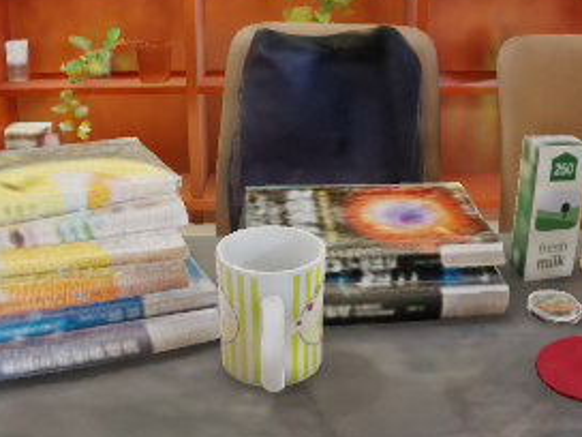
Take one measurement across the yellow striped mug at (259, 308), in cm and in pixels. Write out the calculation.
Real size ≈ 7.2 cm
Edge pixels: (220, 308), (323, 308)
Apparent size = 323 - 220 = 103 px
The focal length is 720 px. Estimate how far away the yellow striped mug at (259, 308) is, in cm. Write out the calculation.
Distance = focal length * real size / apparent size = 720 * 7.2 / 103 = 50.3 cm
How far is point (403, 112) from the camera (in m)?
1.153
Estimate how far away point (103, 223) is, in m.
0.580
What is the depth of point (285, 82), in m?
1.213
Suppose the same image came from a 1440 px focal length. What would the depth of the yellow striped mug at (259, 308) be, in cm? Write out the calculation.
Distance = focal length * real size / apparent size = 1440 * 7.2 / 103 = 100.7 cm
